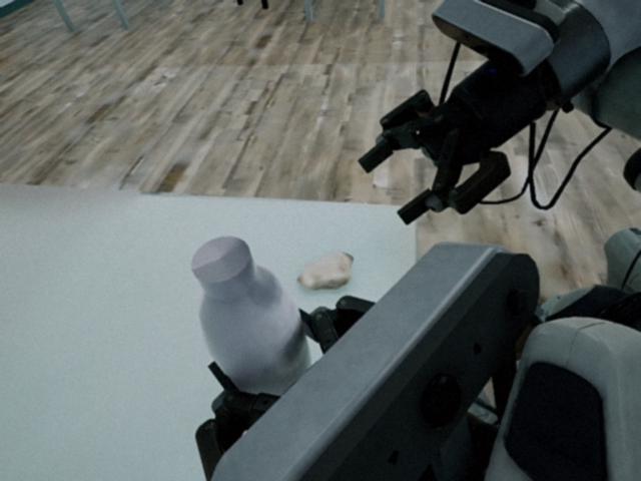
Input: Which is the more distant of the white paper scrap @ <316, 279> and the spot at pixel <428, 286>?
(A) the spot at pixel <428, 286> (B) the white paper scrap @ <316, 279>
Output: (B) the white paper scrap @ <316, 279>
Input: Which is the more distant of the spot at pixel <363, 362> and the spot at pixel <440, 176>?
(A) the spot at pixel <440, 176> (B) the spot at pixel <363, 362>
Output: (A) the spot at pixel <440, 176>
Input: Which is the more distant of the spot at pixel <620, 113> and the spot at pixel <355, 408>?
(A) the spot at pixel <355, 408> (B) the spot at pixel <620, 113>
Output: (B) the spot at pixel <620, 113>
